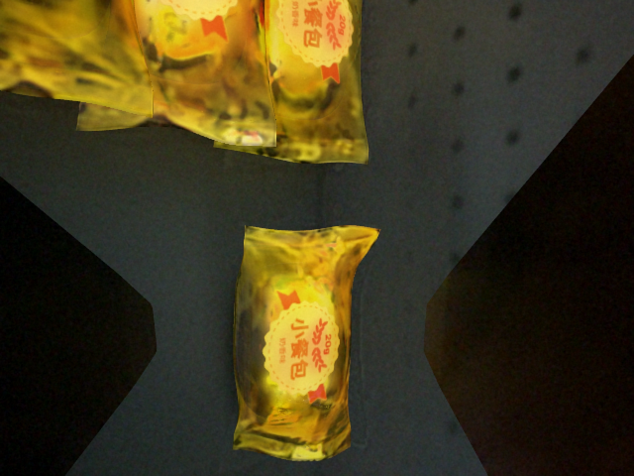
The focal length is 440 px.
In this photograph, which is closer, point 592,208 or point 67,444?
point 592,208

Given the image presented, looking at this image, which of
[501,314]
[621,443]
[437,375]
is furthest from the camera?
[437,375]

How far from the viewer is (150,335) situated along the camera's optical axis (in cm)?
9.6

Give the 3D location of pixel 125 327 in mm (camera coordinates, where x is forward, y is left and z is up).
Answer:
(84, 36, -17)

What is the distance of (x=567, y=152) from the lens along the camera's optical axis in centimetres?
4.6

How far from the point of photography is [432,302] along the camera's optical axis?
0.093 metres

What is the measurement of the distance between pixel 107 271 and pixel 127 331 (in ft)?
0.047

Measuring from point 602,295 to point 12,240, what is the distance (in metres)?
0.066

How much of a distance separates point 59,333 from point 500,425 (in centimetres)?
6.4

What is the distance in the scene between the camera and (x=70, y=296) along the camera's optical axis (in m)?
0.067

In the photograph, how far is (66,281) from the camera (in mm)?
66

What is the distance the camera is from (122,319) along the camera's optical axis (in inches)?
3.26

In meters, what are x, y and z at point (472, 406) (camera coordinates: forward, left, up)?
(0.072, -0.025, -0.027)

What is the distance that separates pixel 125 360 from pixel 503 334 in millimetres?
67

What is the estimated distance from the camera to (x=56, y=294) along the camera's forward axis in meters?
0.064

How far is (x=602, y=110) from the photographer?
0.133 feet

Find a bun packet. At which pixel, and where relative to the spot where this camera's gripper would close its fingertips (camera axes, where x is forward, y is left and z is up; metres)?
(281, 326), offset (0.095, 0.009, -0.019)

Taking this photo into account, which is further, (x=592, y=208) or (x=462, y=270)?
(x=462, y=270)
